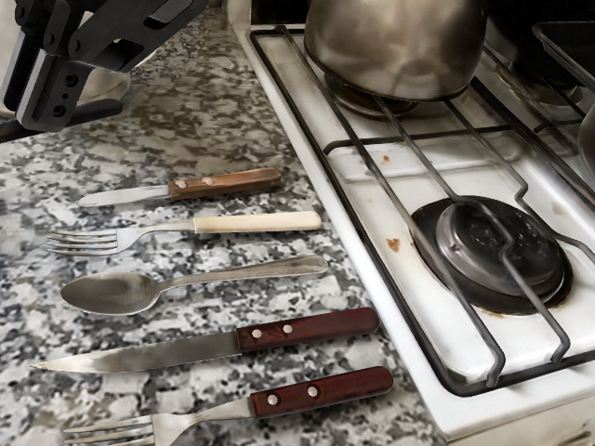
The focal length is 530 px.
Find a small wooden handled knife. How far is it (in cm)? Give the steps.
Location: (151, 193)
Edge pixels: (77, 205), (281, 175)
Apparent size = sqrt((281 - 77)^2 + (205 - 175)^2) = 206 px
Physical size ≈ 15.7 cm
Distance = focal length * physical size / apparent size = 530 * 15.7 / 206 = 40.4 cm
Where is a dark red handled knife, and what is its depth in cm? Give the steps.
Location: (191, 353)
Edge pixels: (57, 370), (379, 318)
Apparent size = sqrt((379 - 57)^2 + (370 - 318)^2) = 326 px
Physical size ≈ 19.6 cm
Distance = focal length * physical size / apparent size = 530 * 19.6 / 326 = 31.9 cm
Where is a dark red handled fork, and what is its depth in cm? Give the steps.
Location: (311, 395)
Edge pixels: (91, 443), (393, 381)
Apparent size = sqrt((393 - 91)^2 + (443 - 381)^2) = 308 px
Physical size ≈ 17.2 cm
Distance = focal length * physical size / apparent size = 530 * 17.2 / 308 = 29.6 cm
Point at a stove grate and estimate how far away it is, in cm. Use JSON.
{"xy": [421, 338], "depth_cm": 36.5}
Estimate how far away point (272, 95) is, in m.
0.551
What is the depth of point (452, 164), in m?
0.553
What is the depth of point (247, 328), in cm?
32.9
